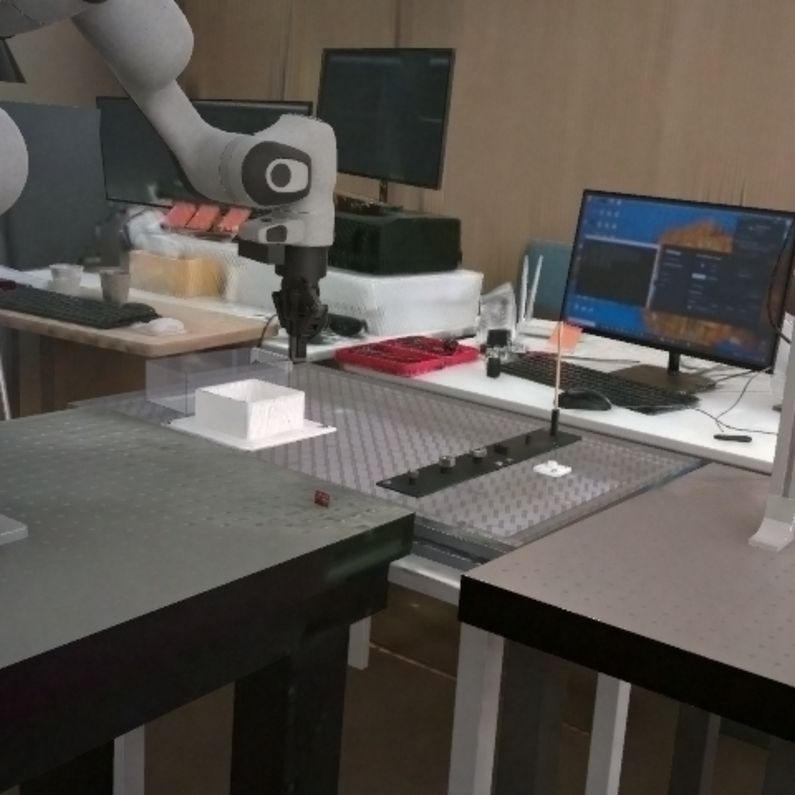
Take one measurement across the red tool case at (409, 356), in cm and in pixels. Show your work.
True span ≈ 33.2 cm
Edge pixels: (334, 356), (478, 356)
Span in pixels = 478 - 334 = 144 px
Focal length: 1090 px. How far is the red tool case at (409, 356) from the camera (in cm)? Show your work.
Distance = focal length × true span / span in pixels = 1090 × 33.2 / 144 = 251.3 cm
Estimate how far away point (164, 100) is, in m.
1.421
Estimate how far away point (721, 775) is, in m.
2.177
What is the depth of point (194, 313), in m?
2.484
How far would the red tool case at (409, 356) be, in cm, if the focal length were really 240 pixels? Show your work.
Distance = focal length × true span / span in pixels = 240 × 33.2 / 144 = 55.3 cm
